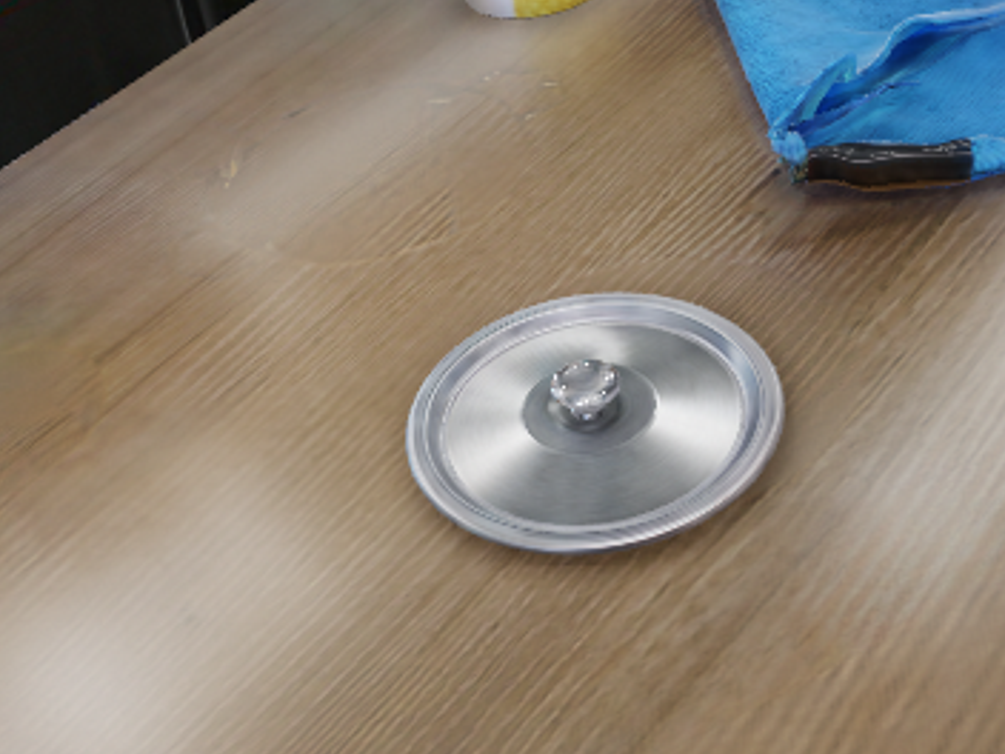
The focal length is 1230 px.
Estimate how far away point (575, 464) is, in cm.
31.2
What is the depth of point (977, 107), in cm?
38.4
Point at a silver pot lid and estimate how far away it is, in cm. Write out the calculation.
Location: (549, 458)
Edge pixels: (408, 422), (782, 422)
Span in the image = 782 - 408 = 374 px
Physical span ≈ 9.8 cm
Depth = focal length · physical span / span in the image = 1230 · 9.8 / 374 = 32.2 cm
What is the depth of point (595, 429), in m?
0.318
